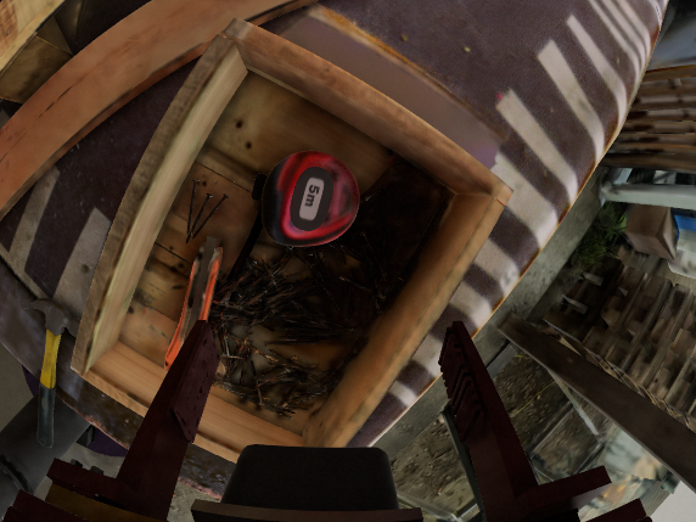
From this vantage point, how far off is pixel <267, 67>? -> 9.1 inches
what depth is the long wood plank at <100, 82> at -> 9.7 inches
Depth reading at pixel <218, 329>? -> 11.5 inches
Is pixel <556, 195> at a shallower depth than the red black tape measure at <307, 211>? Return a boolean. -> False
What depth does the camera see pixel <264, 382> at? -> 12.1 inches
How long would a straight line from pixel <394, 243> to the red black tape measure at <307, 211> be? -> 3.6 inches
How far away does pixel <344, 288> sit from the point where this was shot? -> 11.8 inches
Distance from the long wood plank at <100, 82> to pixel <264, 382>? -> 13.6 inches
